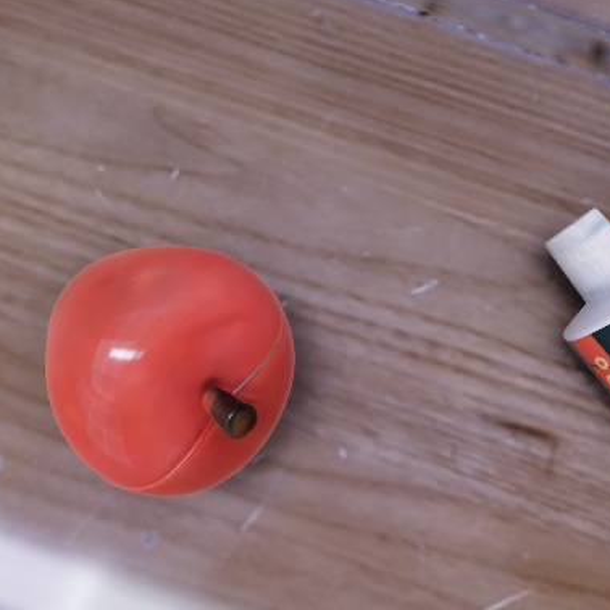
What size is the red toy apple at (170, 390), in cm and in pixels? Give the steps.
True size ~ 5.4 cm
Edges: (170, 245), (170, 496)
Size in pixels = 496 - 245 = 251 px
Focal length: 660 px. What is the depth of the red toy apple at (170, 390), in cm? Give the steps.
Depth = focal length * true size / size in pixels = 660 * 5.4 / 251 = 14.2 cm
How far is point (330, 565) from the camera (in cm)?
17.2
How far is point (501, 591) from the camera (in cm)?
17.4
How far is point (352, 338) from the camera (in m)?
0.19
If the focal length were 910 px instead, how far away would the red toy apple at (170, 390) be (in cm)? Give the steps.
Depth = focal length * true size / size in pixels = 910 * 5.4 / 251 = 19.6 cm
